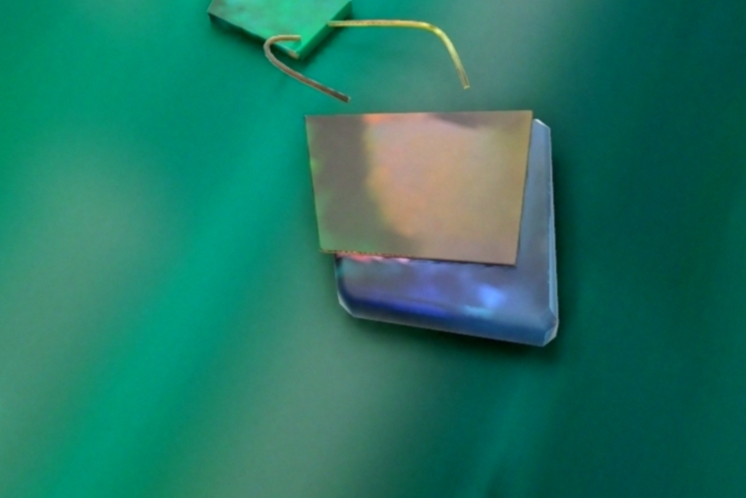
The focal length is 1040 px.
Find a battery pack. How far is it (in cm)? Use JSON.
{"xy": [451, 238], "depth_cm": 24.1}
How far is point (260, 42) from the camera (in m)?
0.296
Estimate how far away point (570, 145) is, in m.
0.271
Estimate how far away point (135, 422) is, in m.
0.239
